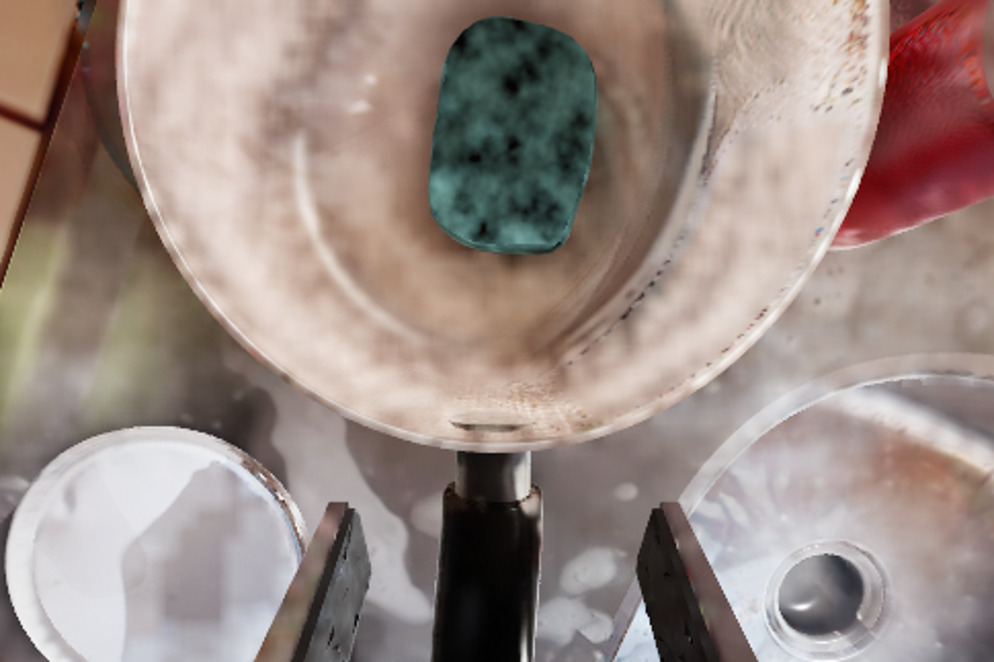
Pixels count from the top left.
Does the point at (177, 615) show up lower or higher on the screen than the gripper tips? lower
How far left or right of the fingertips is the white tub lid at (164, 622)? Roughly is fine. 15 cm to the left
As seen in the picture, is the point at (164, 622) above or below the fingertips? below
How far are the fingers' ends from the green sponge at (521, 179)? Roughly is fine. 11 cm
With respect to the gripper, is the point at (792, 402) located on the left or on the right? right
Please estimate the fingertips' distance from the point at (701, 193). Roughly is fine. 15 cm
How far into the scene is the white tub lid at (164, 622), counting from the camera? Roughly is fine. 20 cm
